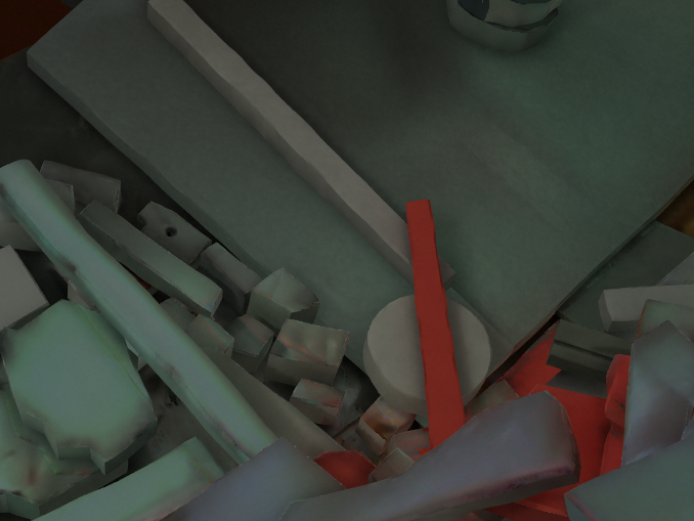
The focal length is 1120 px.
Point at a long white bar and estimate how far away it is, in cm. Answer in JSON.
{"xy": [301, 139], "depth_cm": 72.3}
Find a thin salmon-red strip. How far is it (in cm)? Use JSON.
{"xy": [433, 310], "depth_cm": 65.8}
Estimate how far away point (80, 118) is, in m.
0.750
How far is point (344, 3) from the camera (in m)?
0.815
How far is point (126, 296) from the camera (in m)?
0.608
